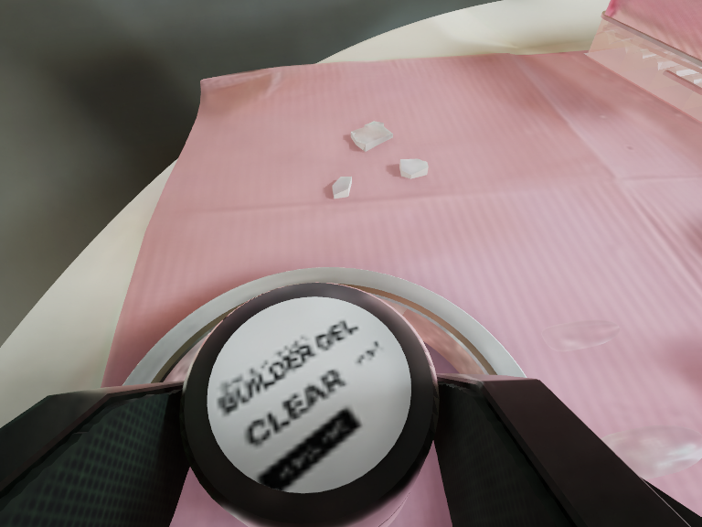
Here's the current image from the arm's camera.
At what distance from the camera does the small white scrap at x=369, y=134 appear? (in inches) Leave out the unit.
6.6
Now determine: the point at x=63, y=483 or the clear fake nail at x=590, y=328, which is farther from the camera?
clear fake nail at x=590, y=328
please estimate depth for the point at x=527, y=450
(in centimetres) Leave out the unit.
3.3
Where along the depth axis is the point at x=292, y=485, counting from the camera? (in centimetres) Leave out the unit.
4.9
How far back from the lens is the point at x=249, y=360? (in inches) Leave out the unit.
2.3
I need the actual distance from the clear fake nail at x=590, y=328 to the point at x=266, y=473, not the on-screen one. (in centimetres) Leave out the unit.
9.6
